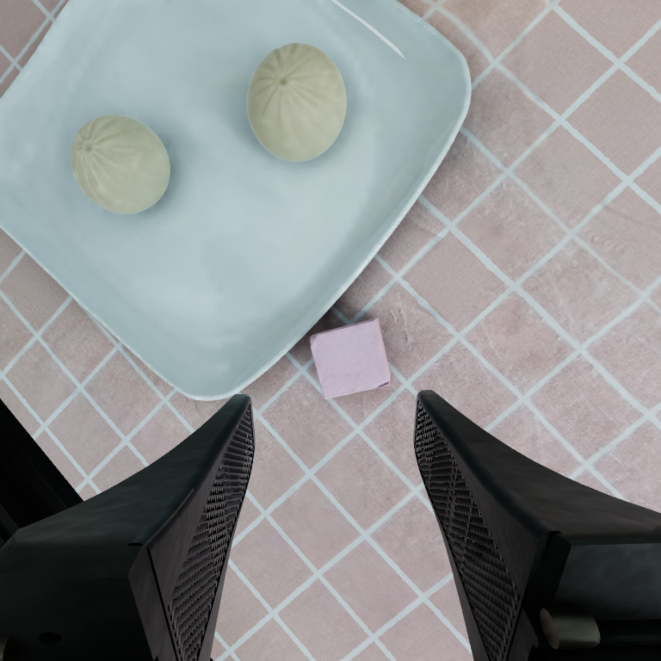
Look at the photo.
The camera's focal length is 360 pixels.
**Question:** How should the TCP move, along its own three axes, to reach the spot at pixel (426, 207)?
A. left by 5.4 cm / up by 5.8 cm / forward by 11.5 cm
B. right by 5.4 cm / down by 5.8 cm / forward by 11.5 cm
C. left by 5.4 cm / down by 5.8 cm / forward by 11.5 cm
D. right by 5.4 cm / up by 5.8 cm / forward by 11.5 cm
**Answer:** D. right by 5.4 cm / up by 5.8 cm / forward by 11.5 cm

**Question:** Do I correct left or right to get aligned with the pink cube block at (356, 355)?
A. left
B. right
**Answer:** B. right

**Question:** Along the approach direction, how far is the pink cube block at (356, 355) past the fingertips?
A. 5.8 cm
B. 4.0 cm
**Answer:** A. 5.8 cm

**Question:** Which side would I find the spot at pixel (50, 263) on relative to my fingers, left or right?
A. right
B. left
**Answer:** B. left

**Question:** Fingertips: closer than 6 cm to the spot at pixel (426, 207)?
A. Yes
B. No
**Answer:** B. No

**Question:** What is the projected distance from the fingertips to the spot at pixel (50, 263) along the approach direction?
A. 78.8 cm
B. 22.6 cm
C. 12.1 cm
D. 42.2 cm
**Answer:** C. 12.1 cm

